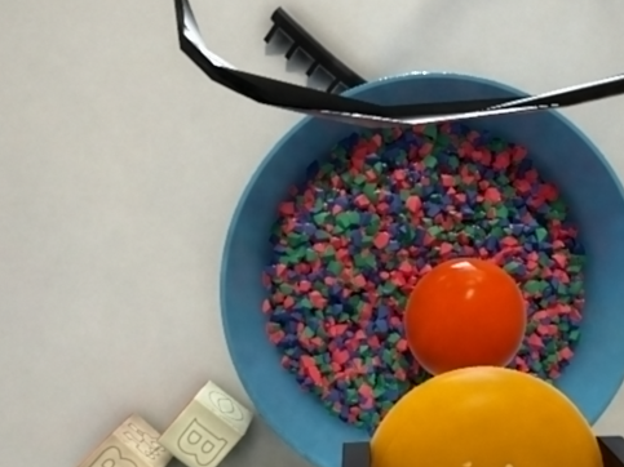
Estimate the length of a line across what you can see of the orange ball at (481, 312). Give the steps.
Real size ≈ 4.8 cm
Endpoints: (404, 323), (524, 307)
Size in pixels = √((524 − 404)² + (323 − 307)²) = 121 px
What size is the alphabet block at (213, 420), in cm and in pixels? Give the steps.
Real size ≈ 4.0 cm
Endpoints: (180, 460), (233, 398)
Size in pixels = √((233 − 180)² + (460 − 398)²) = 82 px
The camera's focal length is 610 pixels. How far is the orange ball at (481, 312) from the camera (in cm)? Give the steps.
Depth = focal length × real size ÷ size in pixels = 610 × 4.8 ÷ 121 = 24.2 cm
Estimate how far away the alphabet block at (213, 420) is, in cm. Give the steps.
Depth = focal length × real size ÷ size in pixels = 610 × 4.0 ÷ 82 = 29.8 cm
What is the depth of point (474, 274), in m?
0.234
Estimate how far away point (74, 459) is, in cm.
32.0
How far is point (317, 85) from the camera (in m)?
0.299
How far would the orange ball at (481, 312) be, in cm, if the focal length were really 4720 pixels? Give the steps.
Depth = focal length × real size ÷ size in pixels = 4720 × 4.8 ÷ 121 = 187.2 cm
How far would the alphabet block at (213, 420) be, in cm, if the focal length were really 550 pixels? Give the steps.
Depth = focal length × real size ÷ size in pixels = 550 × 4.0 ÷ 82 = 26.8 cm
